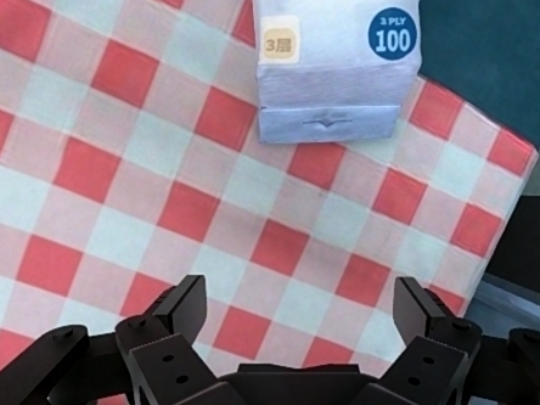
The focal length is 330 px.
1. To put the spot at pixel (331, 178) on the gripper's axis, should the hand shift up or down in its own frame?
Move the gripper up.
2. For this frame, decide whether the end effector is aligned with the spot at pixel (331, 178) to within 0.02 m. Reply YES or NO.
NO.
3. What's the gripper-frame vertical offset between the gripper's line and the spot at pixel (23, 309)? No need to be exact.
It's 0.06 m down.
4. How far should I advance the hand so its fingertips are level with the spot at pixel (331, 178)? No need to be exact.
Approx. 0.14 m.
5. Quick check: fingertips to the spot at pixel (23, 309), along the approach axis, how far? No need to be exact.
0.10 m forward.
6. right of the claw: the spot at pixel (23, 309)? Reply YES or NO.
NO.
